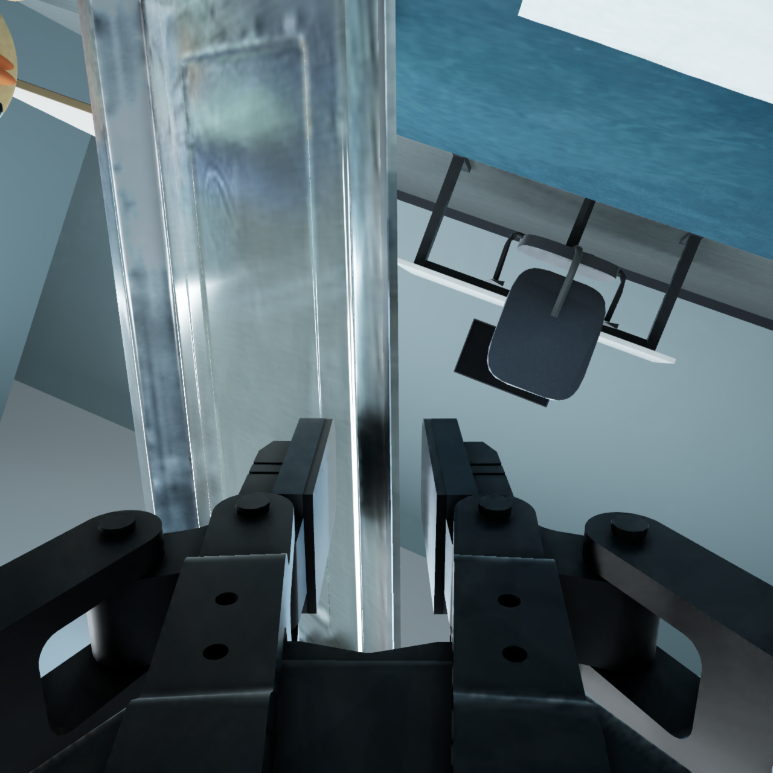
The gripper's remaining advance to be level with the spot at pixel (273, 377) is 6.2cm.
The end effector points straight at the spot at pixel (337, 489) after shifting 1.1cm left and 1.9cm down.
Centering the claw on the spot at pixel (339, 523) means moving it 1.0cm left and 2.8cm down.
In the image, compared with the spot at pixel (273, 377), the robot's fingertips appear lower.
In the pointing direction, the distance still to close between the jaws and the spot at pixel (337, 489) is 3.2cm.
